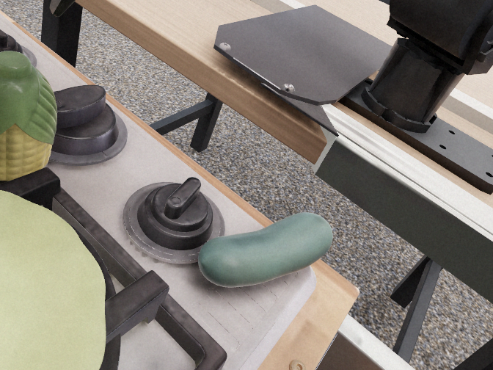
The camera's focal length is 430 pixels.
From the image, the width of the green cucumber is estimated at 22 millimeters.
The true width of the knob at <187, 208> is 35 millimeters.
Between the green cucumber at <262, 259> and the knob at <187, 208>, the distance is 41 millimeters.
